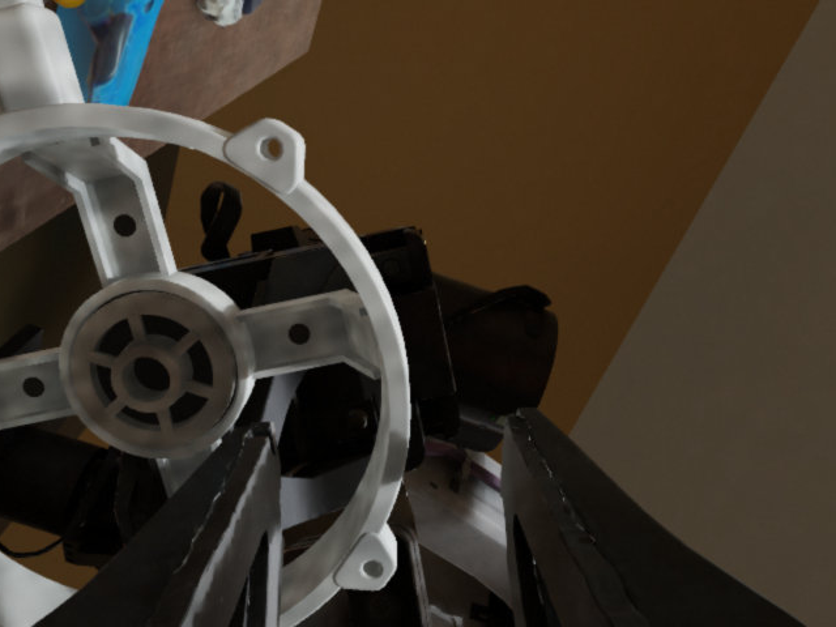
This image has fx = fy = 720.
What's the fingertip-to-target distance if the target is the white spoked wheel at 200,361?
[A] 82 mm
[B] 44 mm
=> B
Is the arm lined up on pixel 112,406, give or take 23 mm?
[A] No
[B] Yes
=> A
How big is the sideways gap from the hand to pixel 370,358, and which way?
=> 3 mm left
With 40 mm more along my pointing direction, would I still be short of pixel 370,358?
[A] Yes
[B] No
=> B
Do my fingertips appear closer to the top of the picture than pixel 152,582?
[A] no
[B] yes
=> B
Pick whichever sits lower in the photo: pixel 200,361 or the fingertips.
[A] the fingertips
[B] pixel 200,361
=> A
